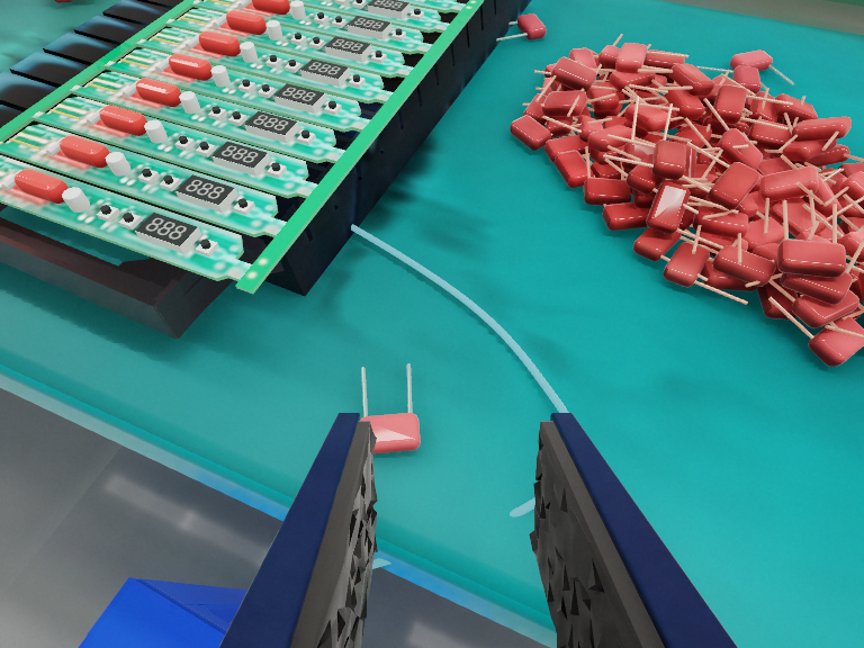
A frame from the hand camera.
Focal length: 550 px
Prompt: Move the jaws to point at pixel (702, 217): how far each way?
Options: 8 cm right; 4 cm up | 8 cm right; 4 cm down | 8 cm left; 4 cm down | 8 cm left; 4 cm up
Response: 8 cm right; 4 cm up

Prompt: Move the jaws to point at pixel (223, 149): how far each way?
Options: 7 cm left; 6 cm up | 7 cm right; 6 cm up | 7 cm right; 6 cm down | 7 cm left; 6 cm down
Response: 7 cm left; 6 cm up

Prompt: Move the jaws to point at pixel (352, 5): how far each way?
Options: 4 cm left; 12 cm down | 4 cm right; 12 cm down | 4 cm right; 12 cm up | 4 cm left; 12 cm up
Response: 4 cm left; 12 cm up

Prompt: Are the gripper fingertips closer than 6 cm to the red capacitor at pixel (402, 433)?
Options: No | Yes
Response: Yes

